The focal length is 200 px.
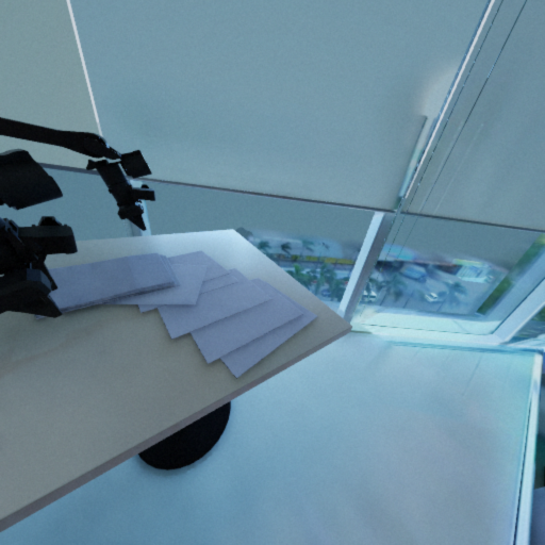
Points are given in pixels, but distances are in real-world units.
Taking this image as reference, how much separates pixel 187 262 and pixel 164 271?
4.13 inches

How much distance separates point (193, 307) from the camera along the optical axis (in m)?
0.52

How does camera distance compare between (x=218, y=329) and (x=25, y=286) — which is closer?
(x=25, y=286)

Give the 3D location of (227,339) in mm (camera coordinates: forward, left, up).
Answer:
(447, 101, -149)

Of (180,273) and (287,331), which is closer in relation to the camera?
(287,331)

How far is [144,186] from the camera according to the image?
669mm

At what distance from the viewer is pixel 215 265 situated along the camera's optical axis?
71.7 cm

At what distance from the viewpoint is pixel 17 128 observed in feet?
1.50

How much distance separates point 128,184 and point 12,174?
0.38m

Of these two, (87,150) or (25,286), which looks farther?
(87,150)

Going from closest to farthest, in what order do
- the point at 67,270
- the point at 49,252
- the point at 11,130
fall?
the point at 49,252 < the point at 11,130 < the point at 67,270

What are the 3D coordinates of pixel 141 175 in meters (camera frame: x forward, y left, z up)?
(0.607, 0.399, 0.296)

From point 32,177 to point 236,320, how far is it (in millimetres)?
415

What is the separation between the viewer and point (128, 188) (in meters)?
0.60

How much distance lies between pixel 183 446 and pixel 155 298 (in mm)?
743

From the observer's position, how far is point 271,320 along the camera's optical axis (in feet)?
1.69

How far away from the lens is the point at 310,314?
560 mm

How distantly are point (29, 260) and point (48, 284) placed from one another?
0.06m

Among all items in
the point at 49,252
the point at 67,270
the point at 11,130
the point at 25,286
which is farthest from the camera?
the point at 67,270

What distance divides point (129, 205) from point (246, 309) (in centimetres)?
45.2

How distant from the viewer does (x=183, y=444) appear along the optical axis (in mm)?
852

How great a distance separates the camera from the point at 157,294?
0.54 meters

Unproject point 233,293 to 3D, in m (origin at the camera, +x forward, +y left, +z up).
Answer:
(0.593, 0.115, -0.062)
